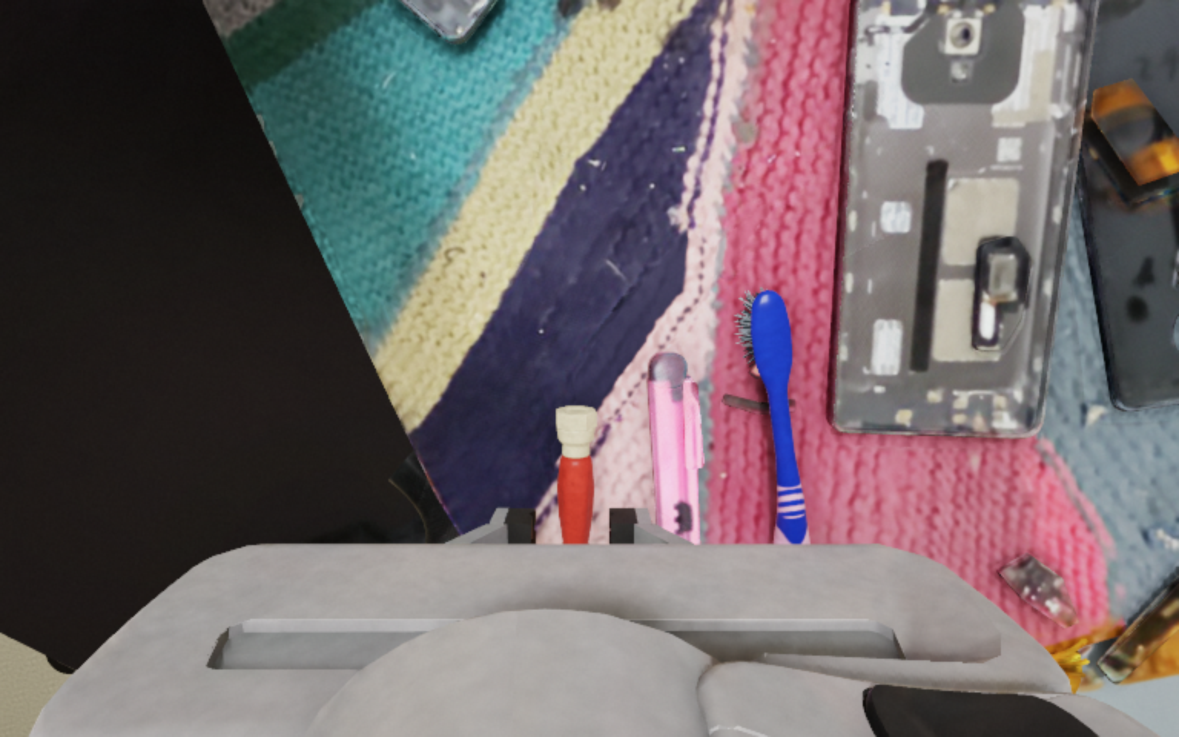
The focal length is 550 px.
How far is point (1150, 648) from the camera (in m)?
0.223
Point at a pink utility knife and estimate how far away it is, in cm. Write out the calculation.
Location: (670, 430)
Edges: (652, 461), (703, 458)
Span in pixels = sqrt((703 - 652)^2 + (461 - 458)^2) = 51 px
Physical span: about 1.9 cm
Depth = focal length * physical span / span in pixels = 550 * 1.9 / 51 = 20.5 cm
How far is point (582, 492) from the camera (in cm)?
20.4
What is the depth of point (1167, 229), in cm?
19.8
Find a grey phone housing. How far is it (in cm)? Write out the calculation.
Location: (914, 189)
Edges: (836, 208), (1069, 222)
Span in pixels = sqrt((1069 - 836)^2 + (222 - 208)^2) = 233 px
Physical span: about 8.3 cm
Depth = focal length * physical span / span in pixels = 550 * 8.3 / 233 = 19.6 cm
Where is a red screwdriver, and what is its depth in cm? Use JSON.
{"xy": [581, 462], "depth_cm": 20.3}
